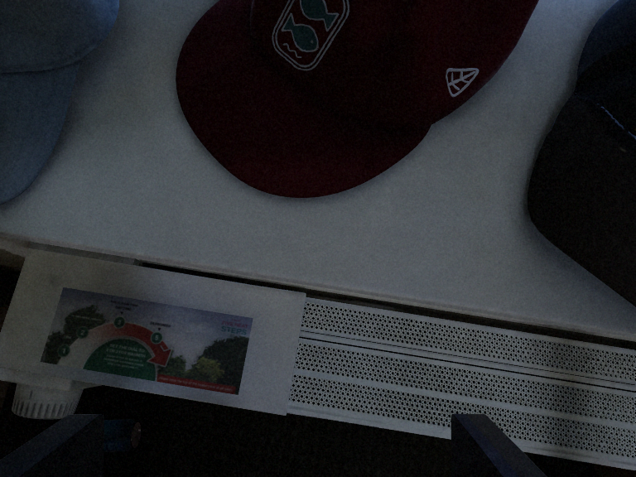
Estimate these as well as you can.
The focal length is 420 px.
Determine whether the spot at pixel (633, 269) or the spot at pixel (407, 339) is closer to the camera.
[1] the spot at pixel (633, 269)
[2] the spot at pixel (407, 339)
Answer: [1] the spot at pixel (633, 269)
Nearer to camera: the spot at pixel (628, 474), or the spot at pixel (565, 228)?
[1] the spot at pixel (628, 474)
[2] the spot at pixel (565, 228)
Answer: [2] the spot at pixel (565, 228)
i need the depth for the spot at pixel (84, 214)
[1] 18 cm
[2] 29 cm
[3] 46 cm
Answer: [2] 29 cm
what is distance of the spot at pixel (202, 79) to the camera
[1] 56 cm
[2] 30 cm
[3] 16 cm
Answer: [2] 30 cm
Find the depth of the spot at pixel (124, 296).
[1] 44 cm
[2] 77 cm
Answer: [1] 44 cm
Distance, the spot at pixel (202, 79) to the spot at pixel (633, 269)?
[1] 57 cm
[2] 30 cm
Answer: [2] 30 cm
